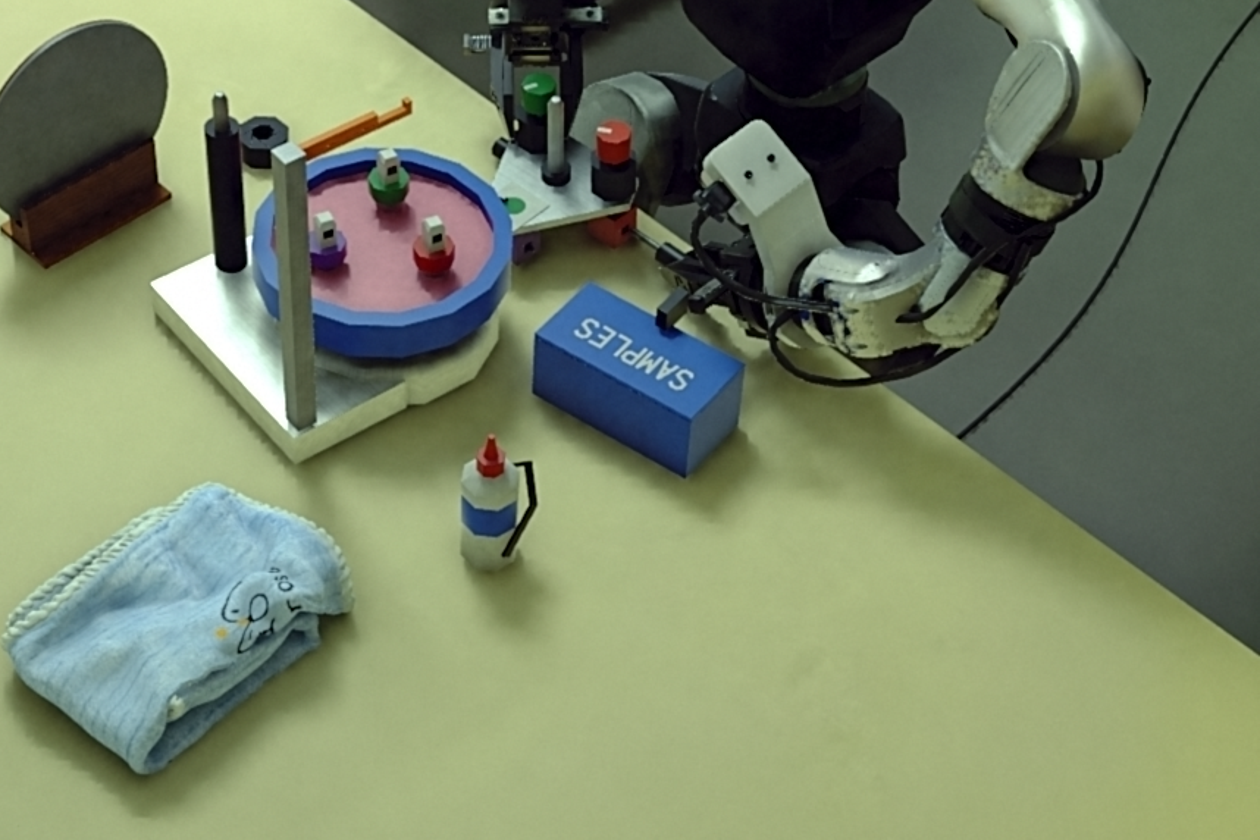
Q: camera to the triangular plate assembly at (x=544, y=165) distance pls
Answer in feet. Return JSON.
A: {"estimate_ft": 5.9}
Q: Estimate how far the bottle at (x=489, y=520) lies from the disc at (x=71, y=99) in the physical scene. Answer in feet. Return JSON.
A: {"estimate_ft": 1.3}
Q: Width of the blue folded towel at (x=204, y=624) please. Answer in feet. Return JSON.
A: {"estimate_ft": 0.4}
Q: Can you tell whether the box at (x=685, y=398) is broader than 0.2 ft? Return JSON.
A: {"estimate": true}
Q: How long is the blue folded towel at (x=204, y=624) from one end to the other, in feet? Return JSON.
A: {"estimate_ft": 0.6}
